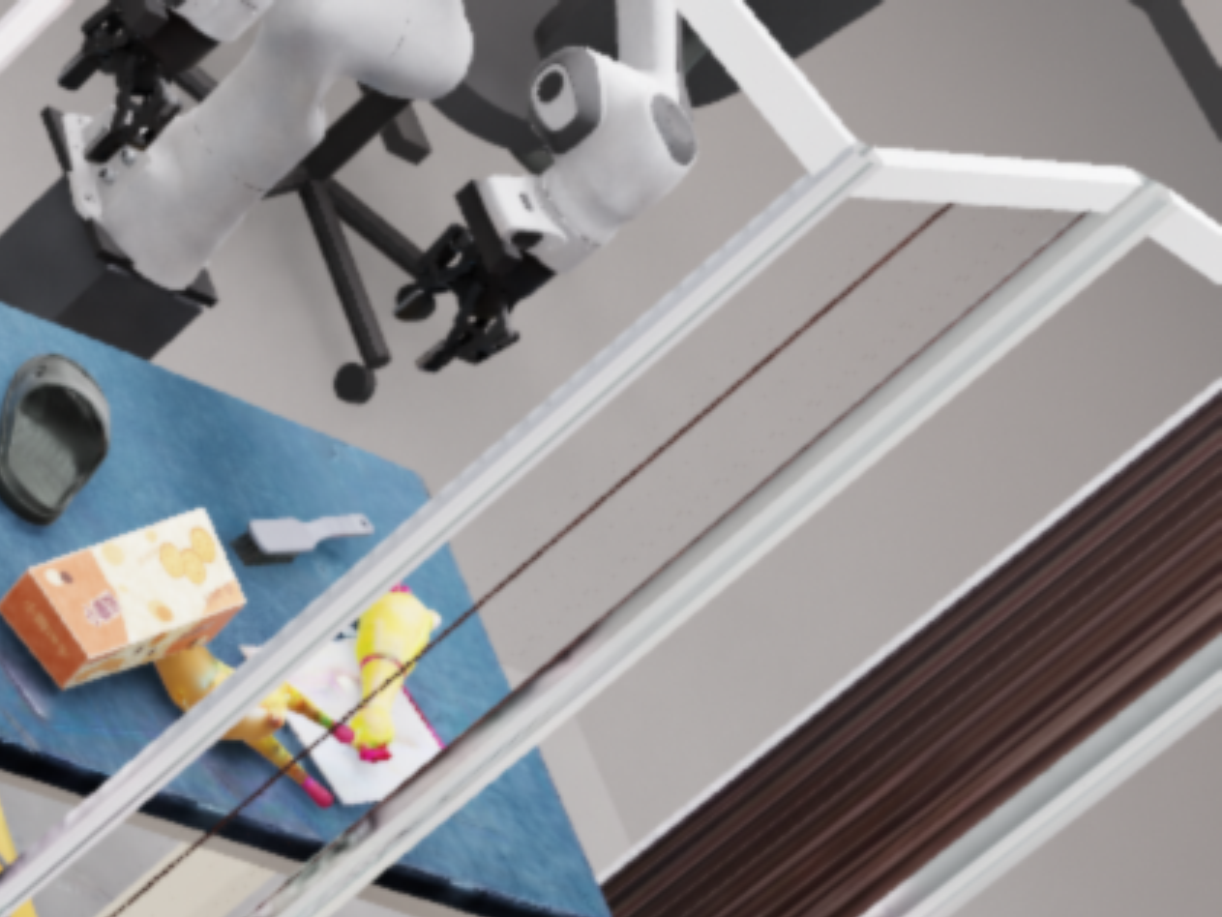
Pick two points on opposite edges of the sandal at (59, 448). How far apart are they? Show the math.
Physical size: about 10.8 cm
Endpoints: (0, 404), (92, 473)
Size in pixels = sqrt((92 - 0)^2 + (473 - 404)^2) = 115 px
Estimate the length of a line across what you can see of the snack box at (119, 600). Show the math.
Physical size: about 11.6 cm
Endpoints: (100, 543), (142, 664)
Size in pixels = sqrt((142 - 100)^2 + (664 - 543)^2) = 128 px
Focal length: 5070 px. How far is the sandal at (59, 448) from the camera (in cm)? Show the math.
Depth = focal length * physical size / size in pixels = 5070 * 10.8 / 115 = 476.1 cm
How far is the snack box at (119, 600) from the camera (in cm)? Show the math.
Depth = focal length * physical size / size in pixels = 5070 * 11.6 / 128 = 459.5 cm
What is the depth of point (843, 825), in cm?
481.0
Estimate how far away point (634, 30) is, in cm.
482.2
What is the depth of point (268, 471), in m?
5.001
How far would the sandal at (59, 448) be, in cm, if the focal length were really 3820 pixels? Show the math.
Depth = focal length * physical size / size in pixels = 3820 * 10.8 / 115 = 358.7 cm
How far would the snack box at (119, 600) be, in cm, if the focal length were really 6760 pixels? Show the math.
Depth = focal length * physical size / size in pixels = 6760 * 11.6 / 128 = 612.6 cm
